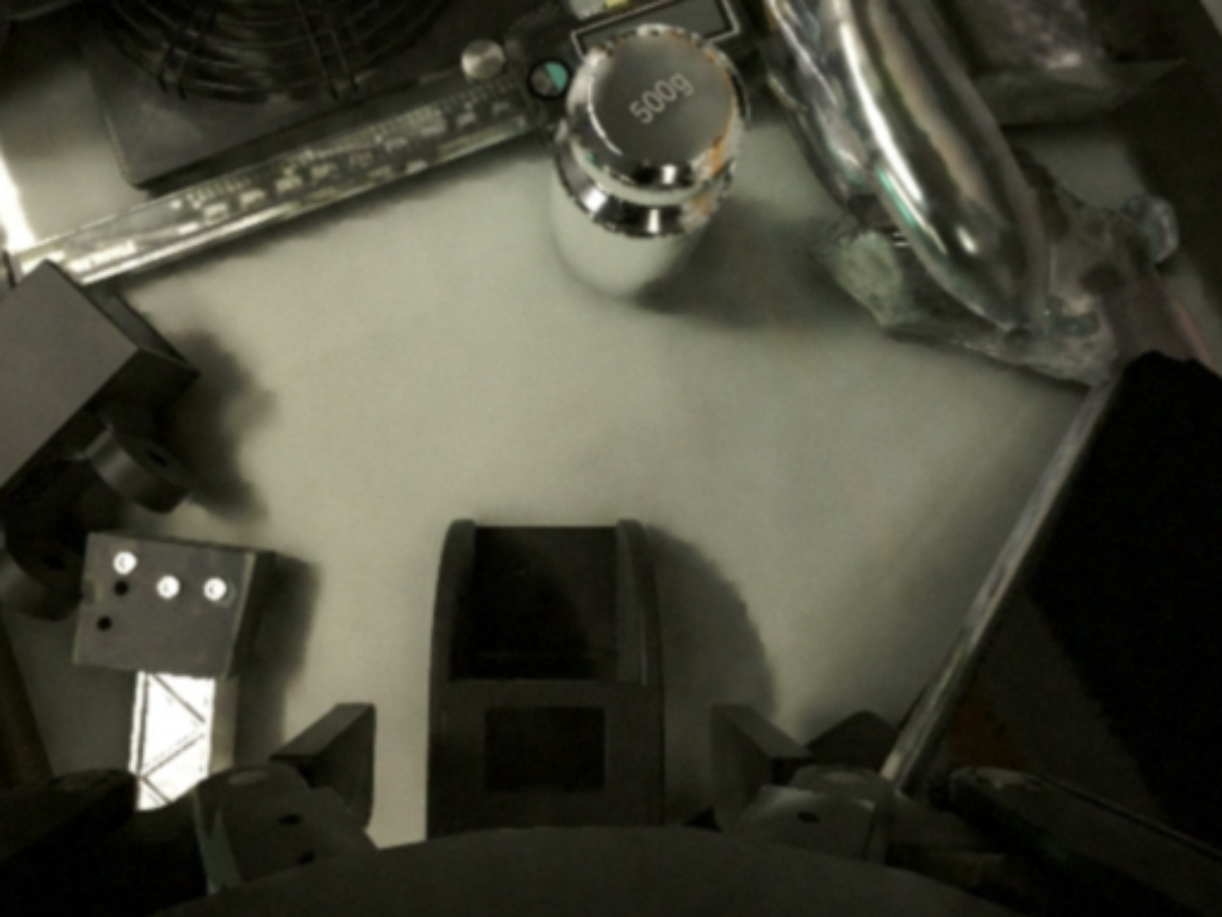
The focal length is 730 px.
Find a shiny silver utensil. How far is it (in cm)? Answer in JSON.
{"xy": [927, 158], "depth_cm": 15.8}
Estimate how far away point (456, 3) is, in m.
0.197
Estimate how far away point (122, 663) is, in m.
0.166
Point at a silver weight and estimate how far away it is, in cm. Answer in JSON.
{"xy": [675, 110], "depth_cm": 13.4}
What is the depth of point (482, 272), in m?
0.195
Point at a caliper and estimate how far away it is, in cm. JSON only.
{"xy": [732, 25], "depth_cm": 18.4}
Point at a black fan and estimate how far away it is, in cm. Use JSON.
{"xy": [372, 1], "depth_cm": 20.0}
